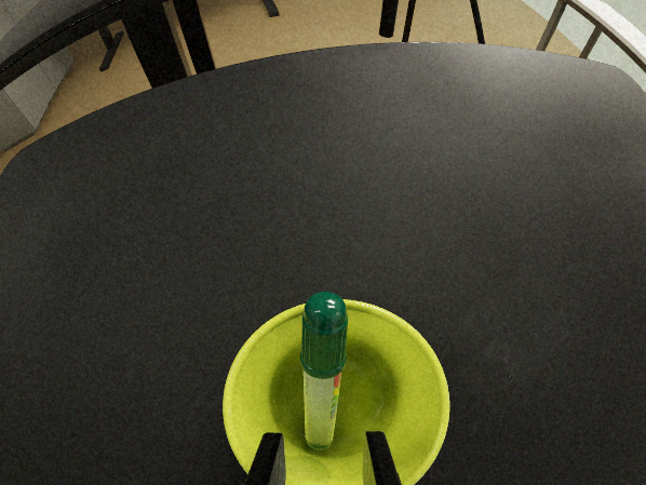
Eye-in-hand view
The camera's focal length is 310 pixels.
<question>Depth reading at the spot at (68,135)?</question>
<answer>30.2 centimeters</answer>
<question>Depth reading at the green marker located at (324,423)?</question>
<answer>13.6 centimeters</answer>
<question>Depth reading at the spot at (158,192)?</question>
<answer>25.6 centimeters</answer>
<question>Depth reading at the spot at (606,423)?</question>
<answer>15.7 centimeters</answer>
<question>Depth reading at the spot at (525,476)?</question>
<answer>15.1 centimeters</answer>
